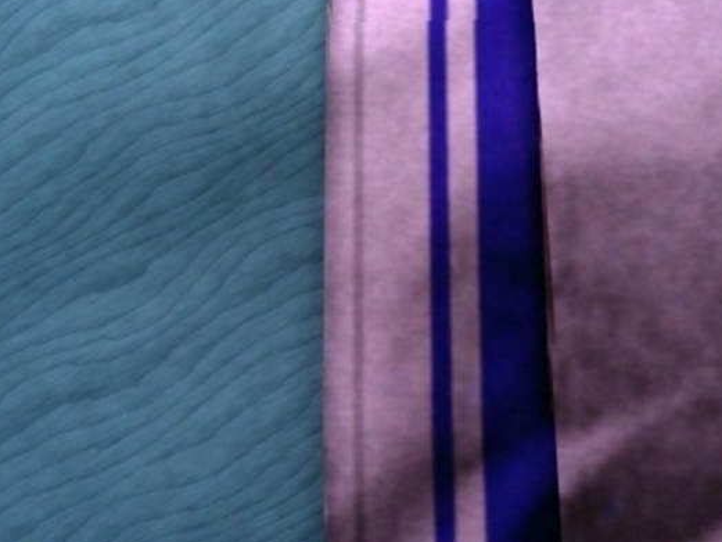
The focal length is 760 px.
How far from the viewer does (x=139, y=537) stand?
17.3 centimetres

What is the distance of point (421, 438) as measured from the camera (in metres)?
0.167

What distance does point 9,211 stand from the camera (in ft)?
0.610

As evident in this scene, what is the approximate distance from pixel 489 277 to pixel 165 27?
101 mm

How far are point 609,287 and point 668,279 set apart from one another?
0.013 meters

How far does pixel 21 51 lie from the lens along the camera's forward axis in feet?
0.628

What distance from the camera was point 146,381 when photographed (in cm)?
17.8

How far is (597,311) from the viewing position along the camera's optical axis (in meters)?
0.159

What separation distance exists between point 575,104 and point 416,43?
0.134 ft

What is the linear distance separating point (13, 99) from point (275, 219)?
0.237 feet

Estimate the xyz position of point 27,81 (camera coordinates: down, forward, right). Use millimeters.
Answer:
(-47, 190, -82)

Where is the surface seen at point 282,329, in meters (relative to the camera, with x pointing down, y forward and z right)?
(0.014, 0.177, -0.018)

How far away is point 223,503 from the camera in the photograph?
17.3 centimetres

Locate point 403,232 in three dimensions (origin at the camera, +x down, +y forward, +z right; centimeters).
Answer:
(-0.9, 17.4, 1.0)

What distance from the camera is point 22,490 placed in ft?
0.579

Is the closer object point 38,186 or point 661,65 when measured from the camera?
point 661,65

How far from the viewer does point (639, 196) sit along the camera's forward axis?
162 millimetres

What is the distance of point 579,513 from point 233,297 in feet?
0.296

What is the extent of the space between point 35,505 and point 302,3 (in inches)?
5.29
